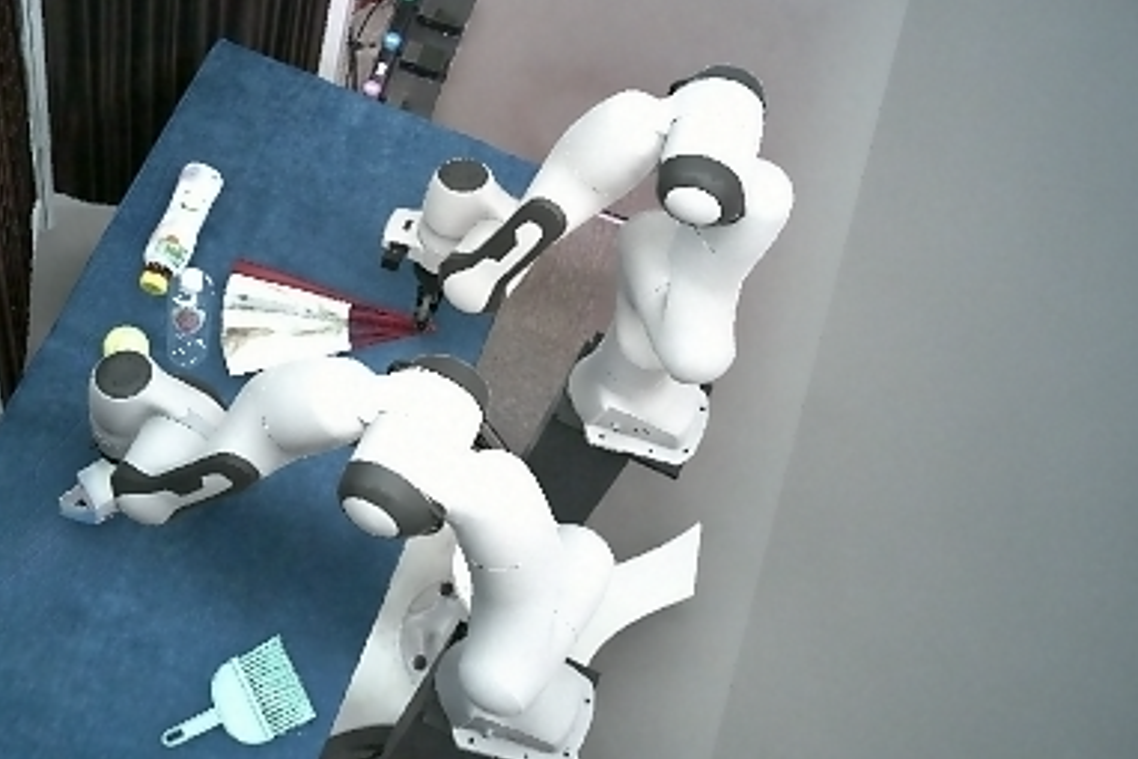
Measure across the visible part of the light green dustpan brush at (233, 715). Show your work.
Actual span ≈ 10.3 cm
Edges: (214, 673), (247, 743)
Span in pixels = √((247 - 214)² + (743 - 673)²) = 77 px
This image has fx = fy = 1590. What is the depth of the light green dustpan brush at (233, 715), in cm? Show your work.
Distance = focal length × actual span / span in pixels = 1590 × 10.3 / 77 = 212.7 cm
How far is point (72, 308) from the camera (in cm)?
236.4
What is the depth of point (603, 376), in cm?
234.6
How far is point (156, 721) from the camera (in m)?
2.102
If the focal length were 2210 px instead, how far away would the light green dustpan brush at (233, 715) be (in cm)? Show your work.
Distance = focal length × actual span / span in pixels = 2210 × 10.3 / 77 = 295.6 cm
